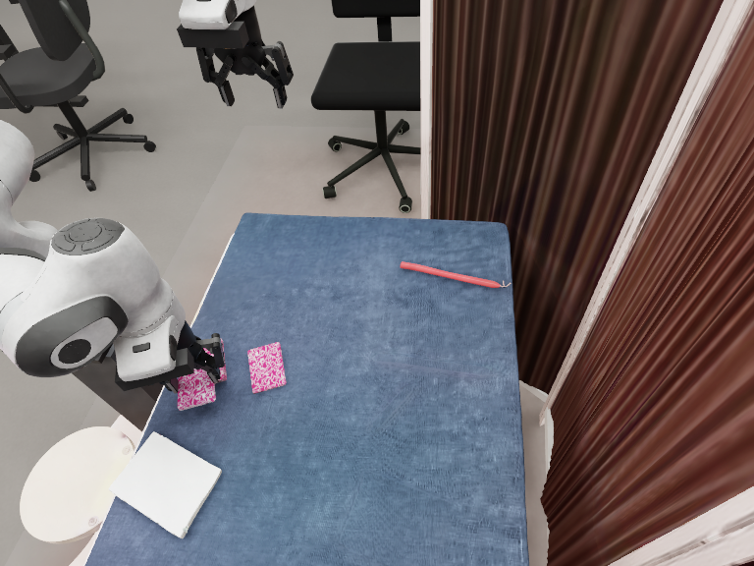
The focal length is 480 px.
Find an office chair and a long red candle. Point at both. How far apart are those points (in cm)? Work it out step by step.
Office chair: pixel (369, 68), depth ≈ 190.3 cm
Long red candle: pixel (423, 269), depth ≈ 93.7 cm
Difference across the image ≈ 84.1 cm
Depth difference = 190.3 − 93.7 = 96.6 cm
Distance = √(difference across the image² + depth difference²) = √(84.1² + 96.6²) = 128.1 cm
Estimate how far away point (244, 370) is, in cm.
83.8
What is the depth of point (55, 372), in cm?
51.1
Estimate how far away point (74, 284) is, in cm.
50.0
